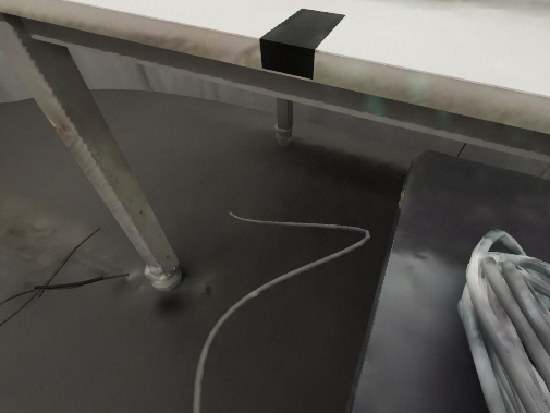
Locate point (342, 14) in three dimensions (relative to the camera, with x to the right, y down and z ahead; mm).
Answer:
(75, -204, 309)

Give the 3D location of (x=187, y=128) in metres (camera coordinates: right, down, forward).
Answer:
(-0.428, -0.403, 1.605)

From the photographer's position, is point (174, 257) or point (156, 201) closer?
point (174, 257)

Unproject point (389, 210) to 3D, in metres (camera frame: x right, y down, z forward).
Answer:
(0.476, 0.018, 1.136)

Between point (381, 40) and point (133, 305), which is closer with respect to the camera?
point (381, 40)

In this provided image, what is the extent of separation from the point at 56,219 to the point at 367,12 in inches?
50.08

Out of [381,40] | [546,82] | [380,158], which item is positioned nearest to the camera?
[546,82]

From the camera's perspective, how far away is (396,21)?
0.973ft

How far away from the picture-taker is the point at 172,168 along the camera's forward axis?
4.521ft

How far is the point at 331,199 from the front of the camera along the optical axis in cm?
119.5

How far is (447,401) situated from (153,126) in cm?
172.7

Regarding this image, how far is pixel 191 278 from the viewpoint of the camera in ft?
3.224

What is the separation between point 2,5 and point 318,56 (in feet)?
1.219

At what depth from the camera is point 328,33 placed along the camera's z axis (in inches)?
10.48

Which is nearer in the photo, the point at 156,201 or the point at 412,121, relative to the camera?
the point at 412,121

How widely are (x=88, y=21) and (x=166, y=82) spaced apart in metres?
1.647

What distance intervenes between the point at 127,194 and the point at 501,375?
2.267 ft

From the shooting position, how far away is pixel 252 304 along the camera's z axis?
90.3 cm

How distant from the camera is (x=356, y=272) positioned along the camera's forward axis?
95.1cm

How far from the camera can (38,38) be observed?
0.442m

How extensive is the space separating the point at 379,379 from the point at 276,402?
29.17 inches

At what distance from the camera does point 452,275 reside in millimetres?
137

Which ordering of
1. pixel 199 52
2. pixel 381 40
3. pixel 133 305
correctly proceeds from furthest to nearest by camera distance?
pixel 133 305 → pixel 199 52 → pixel 381 40
